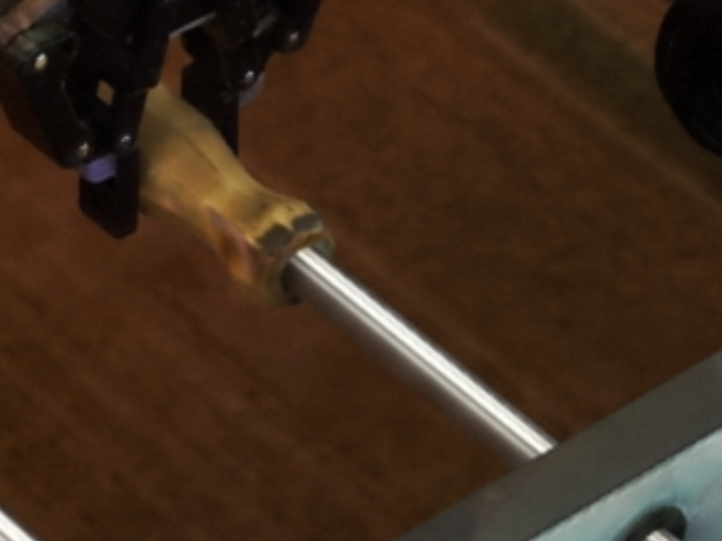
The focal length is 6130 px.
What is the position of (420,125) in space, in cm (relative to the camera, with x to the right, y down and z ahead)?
(3.1, -7.6, 321.0)

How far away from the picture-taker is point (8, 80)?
73.81 inches

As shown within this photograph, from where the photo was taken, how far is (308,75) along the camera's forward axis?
3236 millimetres

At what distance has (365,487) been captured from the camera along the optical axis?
300.6 centimetres

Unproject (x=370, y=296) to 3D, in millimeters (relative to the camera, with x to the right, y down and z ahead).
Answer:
(3, 8, 1897)

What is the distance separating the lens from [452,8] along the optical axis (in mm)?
3282

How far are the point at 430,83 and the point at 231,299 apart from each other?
20.1cm

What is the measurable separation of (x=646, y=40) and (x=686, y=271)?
18.4cm

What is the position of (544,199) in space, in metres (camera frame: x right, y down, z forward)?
(0.095, -0.037, 3.170)

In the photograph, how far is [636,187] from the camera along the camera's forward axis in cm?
318.0

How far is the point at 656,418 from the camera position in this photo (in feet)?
5.99

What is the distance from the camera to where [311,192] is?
3.17 meters

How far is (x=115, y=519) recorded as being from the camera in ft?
9.79

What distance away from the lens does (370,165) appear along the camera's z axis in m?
3.19

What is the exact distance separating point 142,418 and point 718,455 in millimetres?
1225
